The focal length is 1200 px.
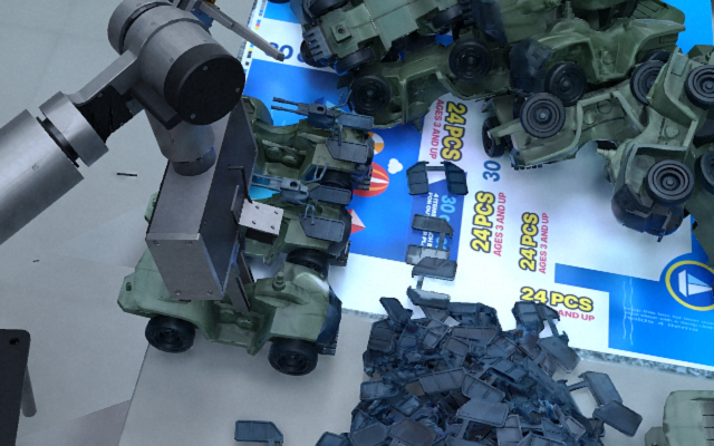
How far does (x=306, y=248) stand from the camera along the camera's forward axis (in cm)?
116.4

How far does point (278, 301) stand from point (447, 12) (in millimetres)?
373

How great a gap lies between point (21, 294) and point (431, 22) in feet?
3.247

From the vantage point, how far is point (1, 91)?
7.350 ft

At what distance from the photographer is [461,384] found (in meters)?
1.061

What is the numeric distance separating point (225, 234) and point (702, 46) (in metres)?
0.677

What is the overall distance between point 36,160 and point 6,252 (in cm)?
131.5

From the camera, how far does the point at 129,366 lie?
1912mm

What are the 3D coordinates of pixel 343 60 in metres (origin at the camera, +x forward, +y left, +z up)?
(1.240, 0.014, 0.168)

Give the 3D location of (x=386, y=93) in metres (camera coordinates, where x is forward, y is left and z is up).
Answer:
(1.254, -0.031, 0.136)

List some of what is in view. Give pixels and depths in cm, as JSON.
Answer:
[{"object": "loose dark panel", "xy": [453, 173], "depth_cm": 128.4}, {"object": "green toy truck", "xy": [305, 325], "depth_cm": 105.1}]

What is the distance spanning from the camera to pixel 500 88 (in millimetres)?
1248

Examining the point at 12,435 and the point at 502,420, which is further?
the point at 12,435

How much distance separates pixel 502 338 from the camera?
3.755ft

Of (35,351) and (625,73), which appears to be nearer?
(625,73)

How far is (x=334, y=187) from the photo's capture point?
1165mm

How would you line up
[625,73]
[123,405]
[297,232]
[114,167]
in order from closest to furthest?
[297,232], [625,73], [123,405], [114,167]

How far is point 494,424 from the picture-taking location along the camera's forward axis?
1031mm
